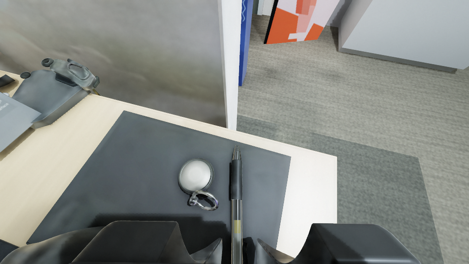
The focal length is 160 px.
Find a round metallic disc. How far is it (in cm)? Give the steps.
Pixel: (190, 174)
Edges: (193, 158), (201, 207)
Span in pixels = √((201 − 193)² + (207 − 158)²) = 50 px
True span ≈ 4.8 cm
Distance from the camera = focal length × true span ÷ span in pixels = 160 × 4.8 ÷ 50 = 15.4 cm
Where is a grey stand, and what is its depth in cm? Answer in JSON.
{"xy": [30, 99], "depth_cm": 21.8}
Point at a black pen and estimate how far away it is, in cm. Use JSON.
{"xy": [237, 194], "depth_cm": 15.2}
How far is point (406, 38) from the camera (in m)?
1.18
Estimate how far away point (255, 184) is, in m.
0.17
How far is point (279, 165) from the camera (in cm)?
17.6
